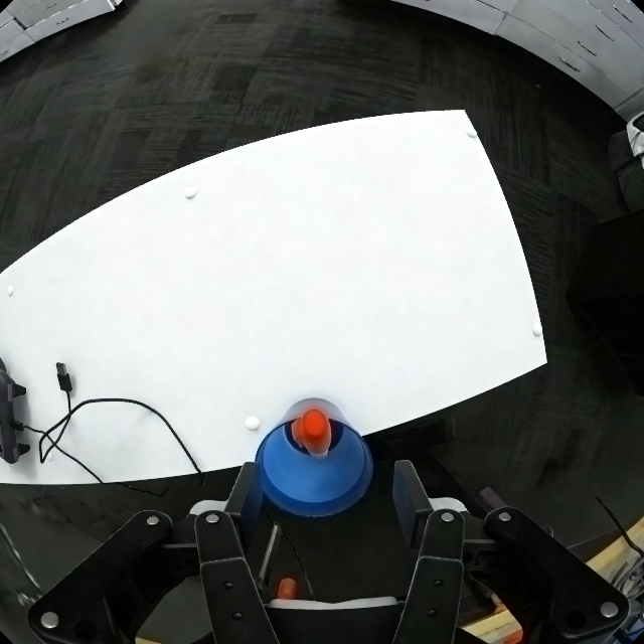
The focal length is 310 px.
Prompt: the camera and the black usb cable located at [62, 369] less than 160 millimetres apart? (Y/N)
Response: N

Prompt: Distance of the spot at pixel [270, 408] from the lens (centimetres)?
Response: Looks like 26.3 centimetres.

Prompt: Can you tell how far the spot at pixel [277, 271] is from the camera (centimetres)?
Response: Roughly 26.3 centimetres from the viewpoint.

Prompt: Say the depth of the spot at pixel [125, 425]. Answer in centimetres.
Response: The camera is 25.9 centimetres from the spot at pixel [125, 425].

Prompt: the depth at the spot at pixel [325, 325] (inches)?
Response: Somewhere near 10.4 inches.

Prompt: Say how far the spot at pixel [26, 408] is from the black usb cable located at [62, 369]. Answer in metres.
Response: I'd say 0.123 metres.

